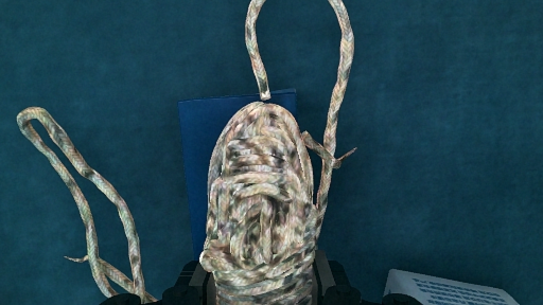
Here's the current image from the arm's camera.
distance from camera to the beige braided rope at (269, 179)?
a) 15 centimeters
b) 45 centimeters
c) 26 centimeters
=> a)
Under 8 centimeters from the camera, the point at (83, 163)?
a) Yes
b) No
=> b)
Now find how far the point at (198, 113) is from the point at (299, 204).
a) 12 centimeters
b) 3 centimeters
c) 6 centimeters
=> c)
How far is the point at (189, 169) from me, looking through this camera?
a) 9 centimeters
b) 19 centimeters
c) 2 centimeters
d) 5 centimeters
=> b)
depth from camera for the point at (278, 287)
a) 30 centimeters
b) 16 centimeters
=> b)
